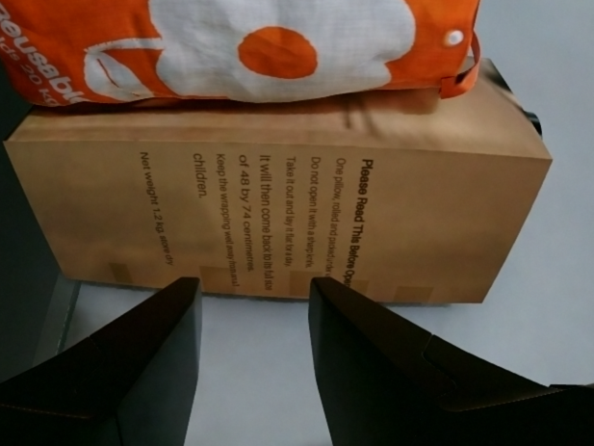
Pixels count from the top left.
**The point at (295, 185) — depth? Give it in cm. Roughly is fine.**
Roughly 34 centimeters

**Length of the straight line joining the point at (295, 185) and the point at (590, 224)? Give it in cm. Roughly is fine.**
Roughly 43 centimeters

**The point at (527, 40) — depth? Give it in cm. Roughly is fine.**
Roughly 71 centimeters

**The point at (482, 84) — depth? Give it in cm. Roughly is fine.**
Roughly 38 centimeters

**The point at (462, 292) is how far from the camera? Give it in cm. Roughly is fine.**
Roughly 42 centimeters

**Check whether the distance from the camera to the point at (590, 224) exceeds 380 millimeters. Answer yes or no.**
Yes

